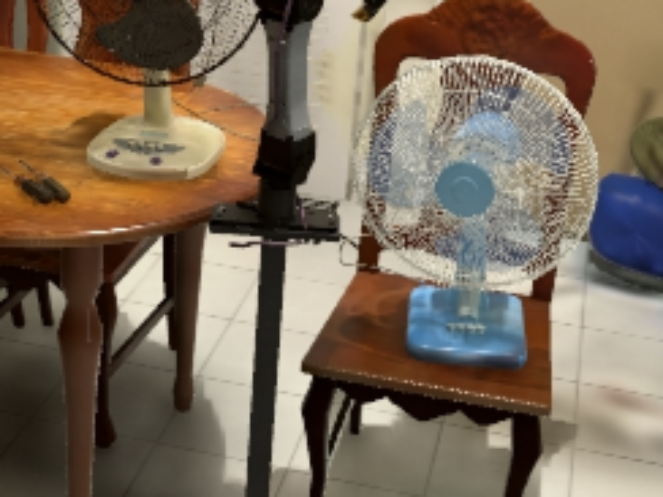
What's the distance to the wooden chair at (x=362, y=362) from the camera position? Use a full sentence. The estimated depth of the wooden chair at (x=362, y=362) from the camera is 2.39 m.
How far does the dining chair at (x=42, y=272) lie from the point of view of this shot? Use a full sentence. The z-distance from the camera to the dining chair at (x=42, y=272) is 2.66 m.
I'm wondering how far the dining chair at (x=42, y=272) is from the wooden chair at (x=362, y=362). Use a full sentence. The wooden chair at (x=362, y=362) and the dining chair at (x=42, y=272) sit about 0.73 m from each other.
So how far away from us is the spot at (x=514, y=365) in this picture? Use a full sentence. From the lens, the spot at (x=514, y=365) is about 2.40 m away.
